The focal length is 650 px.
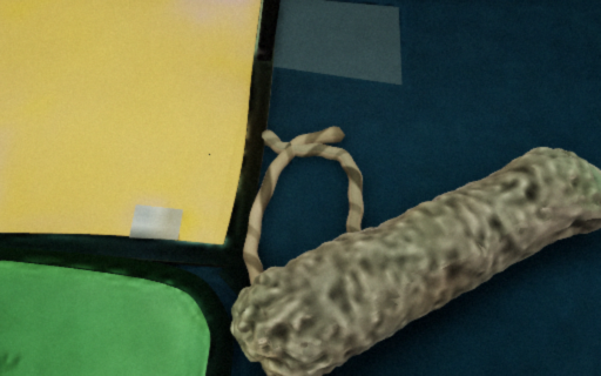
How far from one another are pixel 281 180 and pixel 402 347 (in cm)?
10.0

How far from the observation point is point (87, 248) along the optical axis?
30.9cm

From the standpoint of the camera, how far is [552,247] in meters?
0.308

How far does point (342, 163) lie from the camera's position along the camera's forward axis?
1.078 feet

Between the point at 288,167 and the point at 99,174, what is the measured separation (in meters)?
0.095

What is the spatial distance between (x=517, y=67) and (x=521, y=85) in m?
0.012

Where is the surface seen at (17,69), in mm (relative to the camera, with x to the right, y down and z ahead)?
(-156, -65, 361)

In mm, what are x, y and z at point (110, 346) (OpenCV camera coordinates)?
(-83, 69, 288)

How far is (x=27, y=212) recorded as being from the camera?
0.320 m

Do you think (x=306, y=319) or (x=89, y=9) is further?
(x=89, y=9)

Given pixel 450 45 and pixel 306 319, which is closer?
pixel 306 319

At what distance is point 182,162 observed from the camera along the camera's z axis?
0.331 meters

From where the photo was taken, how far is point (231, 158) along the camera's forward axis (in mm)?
331

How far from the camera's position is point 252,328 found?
255 millimetres

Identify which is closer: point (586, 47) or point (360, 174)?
point (360, 174)

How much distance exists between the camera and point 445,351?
28.6cm

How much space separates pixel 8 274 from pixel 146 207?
0.069m
